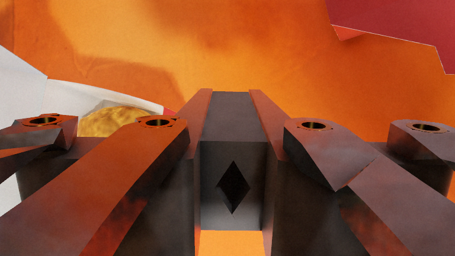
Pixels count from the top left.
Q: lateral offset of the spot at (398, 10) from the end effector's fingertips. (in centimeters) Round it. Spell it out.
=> Right: eight centimetres.
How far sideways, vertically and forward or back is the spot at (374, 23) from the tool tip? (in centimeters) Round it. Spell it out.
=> Right: seven centimetres, then up: four centimetres, then forward: five centimetres.
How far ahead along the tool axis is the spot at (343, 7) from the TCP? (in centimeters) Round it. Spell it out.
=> Six centimetres.
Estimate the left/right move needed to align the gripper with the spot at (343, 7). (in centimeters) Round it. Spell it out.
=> Right: six centimetres.
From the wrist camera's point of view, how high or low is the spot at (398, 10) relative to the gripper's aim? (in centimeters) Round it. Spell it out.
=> Up: four centimetres.
